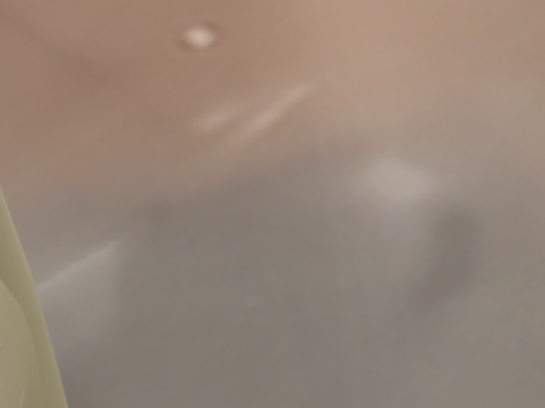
**Question:** Give me the direct distance from the surface at 235,72 to the surface at 187,284. Round it. Tell me briefly.
**Answer:** They're about 2in apart.

**Question:** Next, the distance between the surface at 49,120 and the surface at 266,273. Round it. Tell me briefly.
**Answer:** It comes to 2in.

**Question:** What distance separates the surface at 49,120 from the camera? Round it. Tell me briefly.
**Answer:** Depth: 16in.

**Question:** Let me know the depth of the surface at 235,72. Round it. Tell me briefly.
**Answer:** Maybe 16in.

**Question:** How much distance separates the camera from the surface at 266,273? Round it. Tell me briefly.
**Answer:** Somewhere near 15in.

